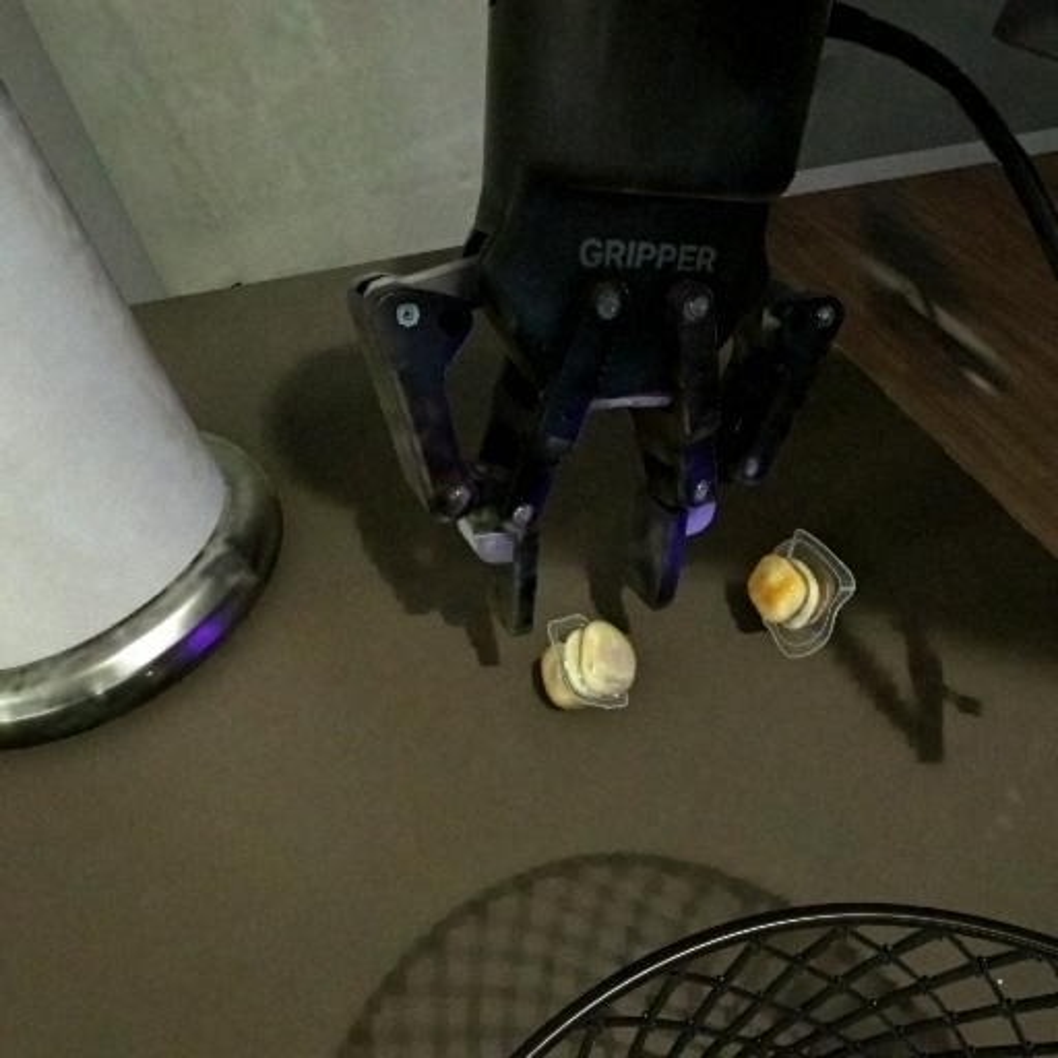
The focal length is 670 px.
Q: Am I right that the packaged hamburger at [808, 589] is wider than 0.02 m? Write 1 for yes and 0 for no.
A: 1
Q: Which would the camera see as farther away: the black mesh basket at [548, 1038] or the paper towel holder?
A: The more distant is the paper towel holder.
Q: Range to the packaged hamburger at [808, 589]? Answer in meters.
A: About 0.236 m.
